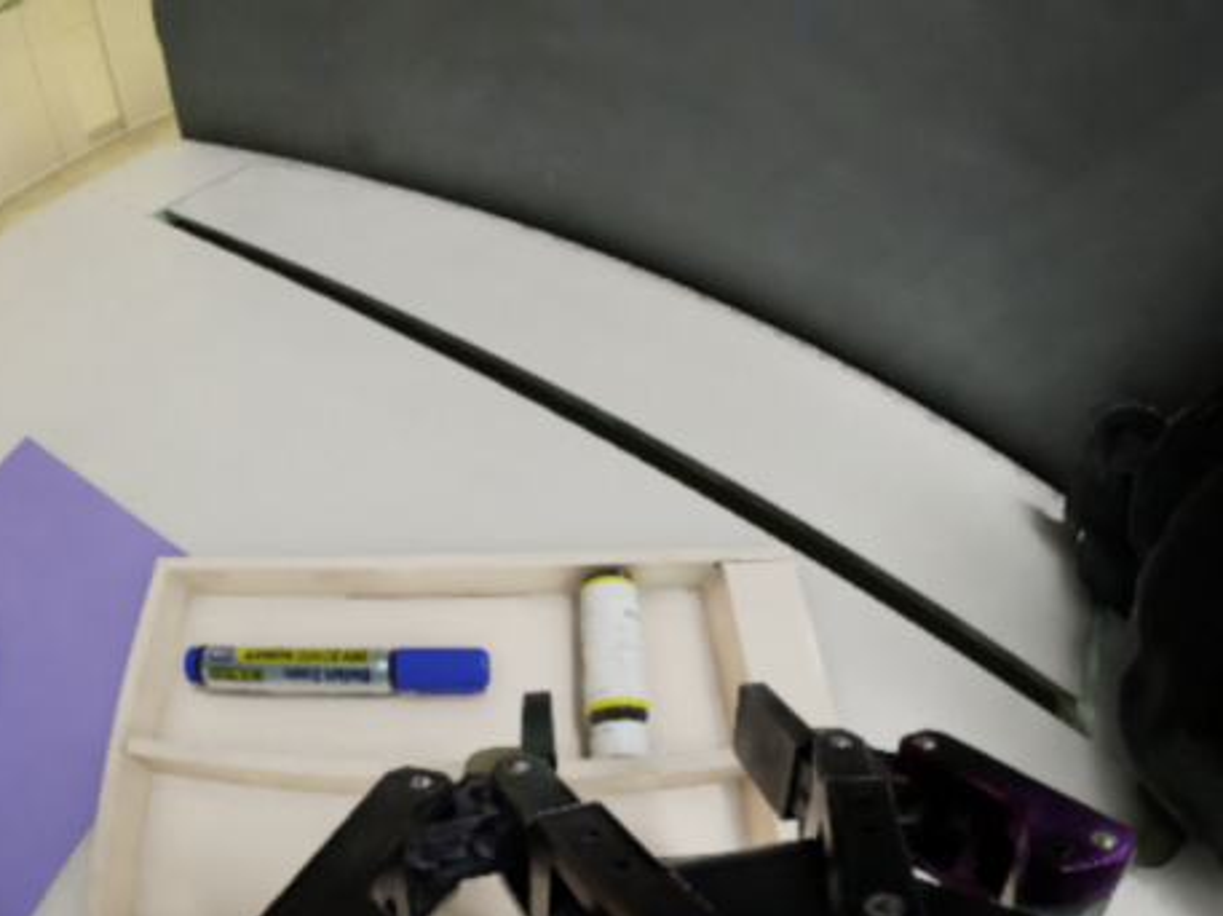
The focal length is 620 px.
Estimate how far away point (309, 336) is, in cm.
39.4
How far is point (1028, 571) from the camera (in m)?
0.29
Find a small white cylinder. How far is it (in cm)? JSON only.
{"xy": [608, 633], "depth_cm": 23.7}
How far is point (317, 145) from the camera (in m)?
0.58
